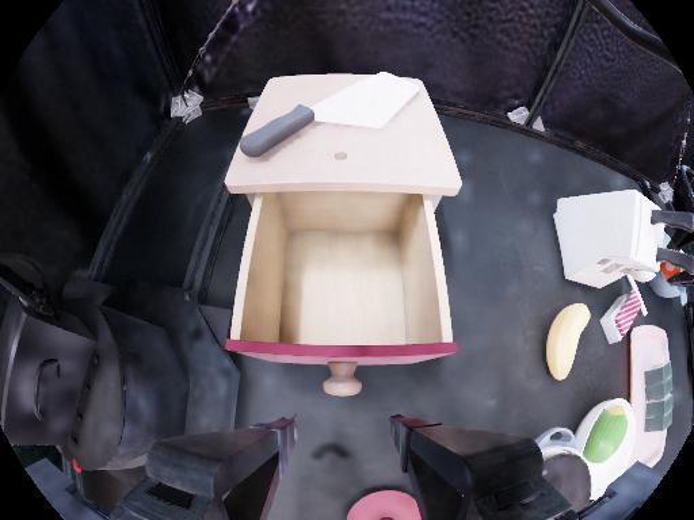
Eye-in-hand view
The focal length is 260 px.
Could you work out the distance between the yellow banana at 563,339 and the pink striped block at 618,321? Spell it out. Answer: One hundred seventeen millimetres.
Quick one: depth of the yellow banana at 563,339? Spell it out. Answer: One hundred eighty-one millimetres.
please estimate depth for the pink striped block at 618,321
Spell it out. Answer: One hundred eighty-six millimetres.
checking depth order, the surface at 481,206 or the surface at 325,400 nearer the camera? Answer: The surface at 325,400.
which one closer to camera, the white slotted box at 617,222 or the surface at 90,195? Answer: The white slotted box at 617,222.
